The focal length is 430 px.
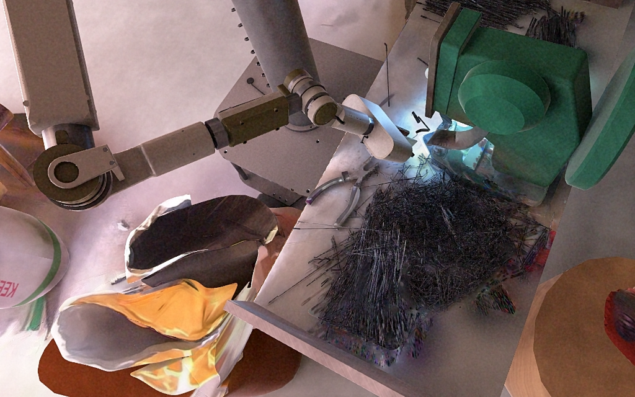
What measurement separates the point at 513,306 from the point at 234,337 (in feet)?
2.07

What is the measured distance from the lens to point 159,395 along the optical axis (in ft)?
3.60

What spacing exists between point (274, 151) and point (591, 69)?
36.15 inches

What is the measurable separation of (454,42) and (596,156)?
256 mm

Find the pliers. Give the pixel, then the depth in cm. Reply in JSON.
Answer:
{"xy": [359, 174], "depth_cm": 95.2}

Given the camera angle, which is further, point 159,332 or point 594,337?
point 159,332

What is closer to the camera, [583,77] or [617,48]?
[583,77]

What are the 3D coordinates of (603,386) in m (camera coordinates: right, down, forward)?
(0.631, 0.416, 0.940)

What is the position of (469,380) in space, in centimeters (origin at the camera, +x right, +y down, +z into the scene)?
(27.3, 32.6, 76.3)

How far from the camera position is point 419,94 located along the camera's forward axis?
1020 mm

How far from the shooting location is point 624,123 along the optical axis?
54.9 cm

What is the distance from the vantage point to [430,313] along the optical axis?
82.0 cm

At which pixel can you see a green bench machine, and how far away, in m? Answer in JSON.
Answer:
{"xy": [536, 118], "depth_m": 0.621}

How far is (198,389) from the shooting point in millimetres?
1071

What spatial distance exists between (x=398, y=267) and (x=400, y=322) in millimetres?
112

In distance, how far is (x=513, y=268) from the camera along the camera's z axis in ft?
2.71

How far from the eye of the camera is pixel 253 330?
116.3cm

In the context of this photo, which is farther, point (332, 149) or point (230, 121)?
point (332, 149)

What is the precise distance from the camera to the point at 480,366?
2.521ft
